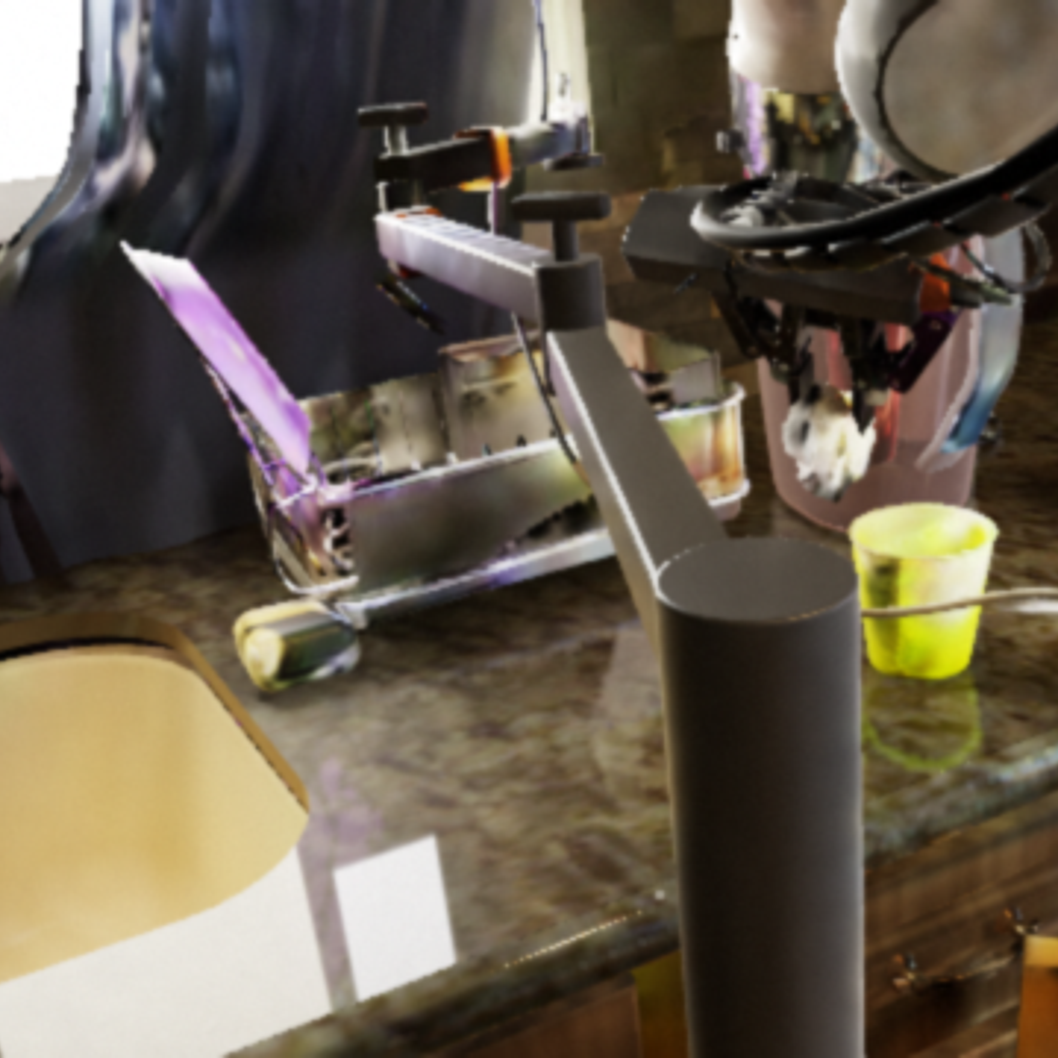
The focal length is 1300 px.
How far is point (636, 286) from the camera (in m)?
1.203
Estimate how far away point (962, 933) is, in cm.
73.1
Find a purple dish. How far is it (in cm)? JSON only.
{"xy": [192, 301], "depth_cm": 73.3}
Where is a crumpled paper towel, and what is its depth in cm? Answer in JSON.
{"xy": [830, 451], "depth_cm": 70.9}
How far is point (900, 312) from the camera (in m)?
0.534
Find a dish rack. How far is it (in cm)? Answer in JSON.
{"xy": [415, 536], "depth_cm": 84.1}
